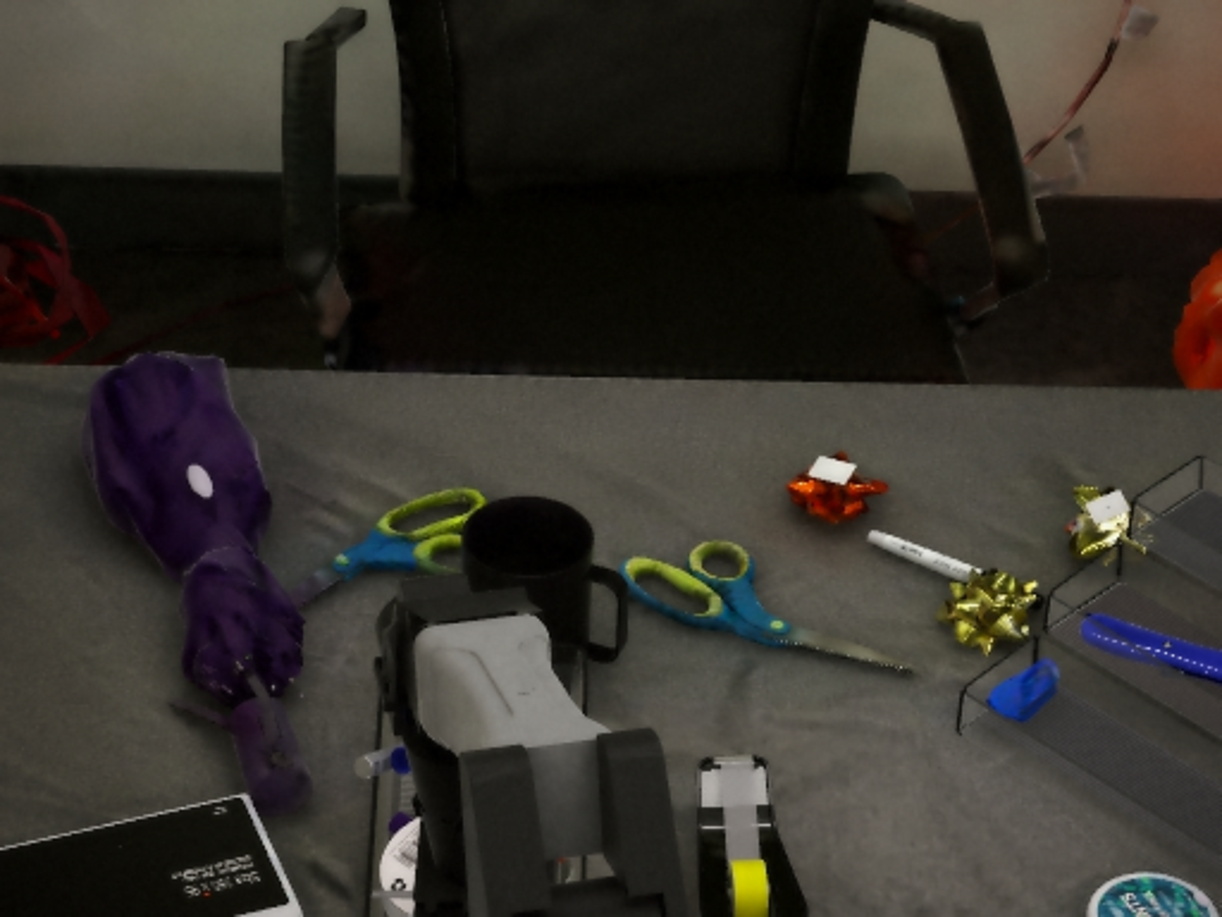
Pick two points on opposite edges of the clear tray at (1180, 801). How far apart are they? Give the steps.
Physical size ≈ 14.1 cm
Opposite edges: (973, 680), (1200, 680)
Size in the image = 1200 − 973 = 227 px
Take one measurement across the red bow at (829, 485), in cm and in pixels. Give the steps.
Physical size ≈ 5.0 cm
Opposite edges: (806, 468), (865, 513)
Size in the image = √((865 − 806)² + (513 − 468)²) = 74 px
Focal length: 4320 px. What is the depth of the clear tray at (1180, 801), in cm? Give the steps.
Distance = focal length × physical size / size in the image = 4320 × 14.1 / 227 = 268.3 cm
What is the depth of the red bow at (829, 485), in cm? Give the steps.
Distance = focal length × physical size / size in the image = 4320 × 5.0 / 74 = 291.9 cm
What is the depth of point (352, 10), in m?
3.59
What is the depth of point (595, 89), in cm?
364.5
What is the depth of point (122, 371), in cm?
283.7
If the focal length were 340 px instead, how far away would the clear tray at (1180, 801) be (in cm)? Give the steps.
Distance = focal length × physical size / size in the image = 340 × 14.1 / 227 = 21.1 cm
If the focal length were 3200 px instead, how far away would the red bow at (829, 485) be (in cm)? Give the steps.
Distance = focal length × physical size / size in the image = 3200 × 5.0 / 74 = 216.2 cm
